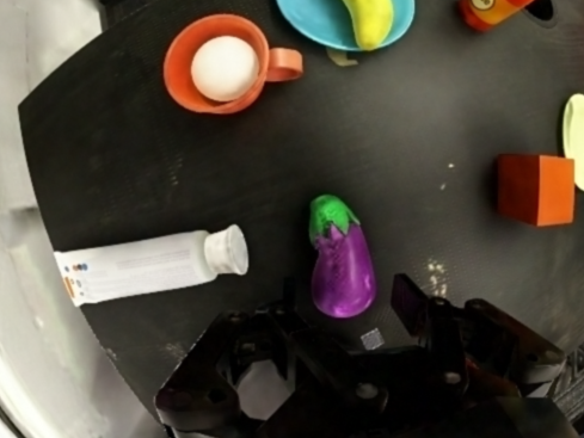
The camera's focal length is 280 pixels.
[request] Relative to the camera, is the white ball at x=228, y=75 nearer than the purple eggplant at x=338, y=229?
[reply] Yep.
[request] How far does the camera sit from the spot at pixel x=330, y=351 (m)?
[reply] Roughly 0.080 metres.
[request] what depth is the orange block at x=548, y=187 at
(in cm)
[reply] Roughly 13.1 centimetres.
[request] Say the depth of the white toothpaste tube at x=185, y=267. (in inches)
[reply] Roughly 6.2 inches.
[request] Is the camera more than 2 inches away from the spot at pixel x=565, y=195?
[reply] Yep.
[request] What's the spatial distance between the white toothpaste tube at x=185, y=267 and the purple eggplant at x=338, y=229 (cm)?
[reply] Roughly 9.2 centimetres.
